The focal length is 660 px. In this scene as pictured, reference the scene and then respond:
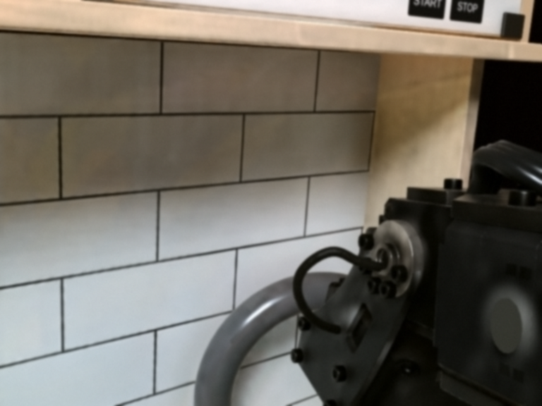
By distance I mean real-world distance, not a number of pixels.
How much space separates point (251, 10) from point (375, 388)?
13.1 cm

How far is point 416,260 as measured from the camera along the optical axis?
152 mm

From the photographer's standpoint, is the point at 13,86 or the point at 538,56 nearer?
the point at 13,86

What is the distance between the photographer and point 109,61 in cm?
29.7

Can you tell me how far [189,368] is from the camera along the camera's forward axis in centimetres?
36.4

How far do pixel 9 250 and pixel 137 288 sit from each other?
0.224 ft

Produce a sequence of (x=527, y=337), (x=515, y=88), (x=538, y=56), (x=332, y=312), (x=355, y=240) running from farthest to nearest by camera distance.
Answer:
(x=515, y=88) → (x=355, y=240) → (x=538, y=56) → (x=332, y=312) → (x=527, y=337)

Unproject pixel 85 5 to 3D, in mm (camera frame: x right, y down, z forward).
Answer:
(-51, -54, 182)

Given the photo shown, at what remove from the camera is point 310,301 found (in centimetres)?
33.5

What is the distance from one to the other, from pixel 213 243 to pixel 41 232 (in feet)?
0.308

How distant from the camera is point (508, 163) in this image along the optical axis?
0.408ft

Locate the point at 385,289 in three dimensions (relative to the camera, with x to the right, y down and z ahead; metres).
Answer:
(0.028, 0.021, 0.160)

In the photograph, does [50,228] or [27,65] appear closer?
[27,65]

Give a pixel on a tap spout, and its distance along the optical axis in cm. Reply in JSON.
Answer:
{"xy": [260, 305], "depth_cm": 32.9}

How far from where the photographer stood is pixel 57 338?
310 mm

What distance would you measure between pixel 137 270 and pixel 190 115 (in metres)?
0.082

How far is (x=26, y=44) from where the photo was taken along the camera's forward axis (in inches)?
10.75

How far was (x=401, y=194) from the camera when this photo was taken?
0.399 m
